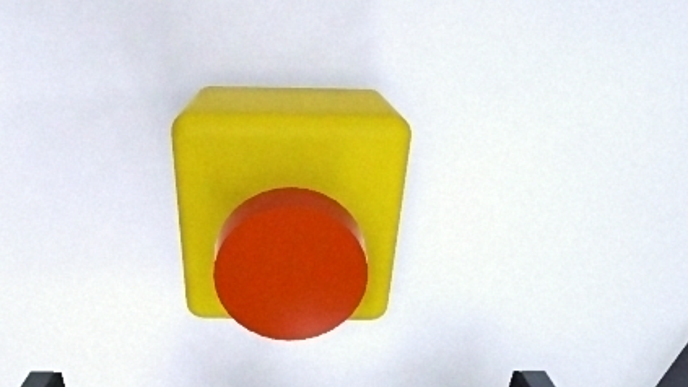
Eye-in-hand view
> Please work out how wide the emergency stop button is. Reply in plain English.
I'd put it at 6.7 cm.
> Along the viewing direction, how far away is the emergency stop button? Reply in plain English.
Estimated at 14.5 cm.
